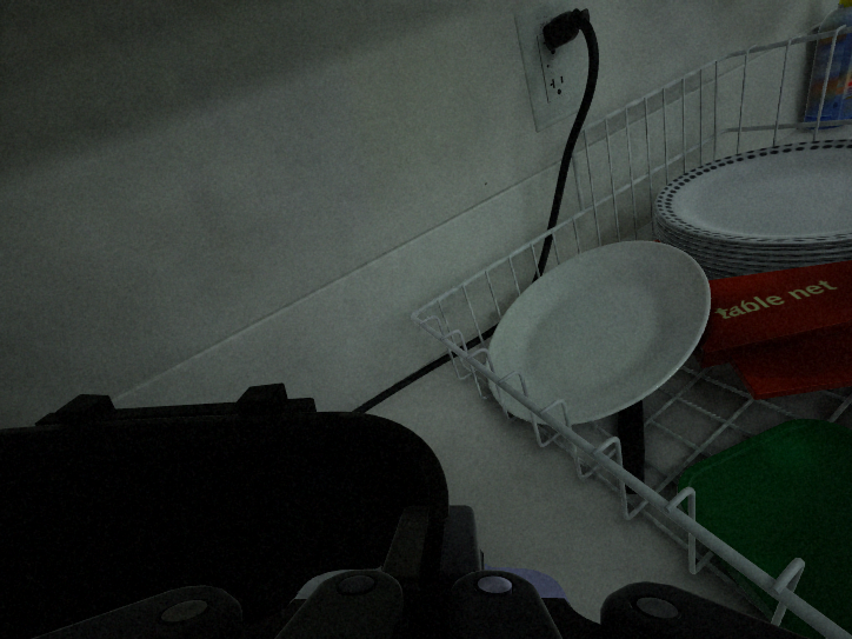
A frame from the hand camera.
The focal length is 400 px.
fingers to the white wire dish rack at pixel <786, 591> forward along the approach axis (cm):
7
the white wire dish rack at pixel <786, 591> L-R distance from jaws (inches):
right by 5
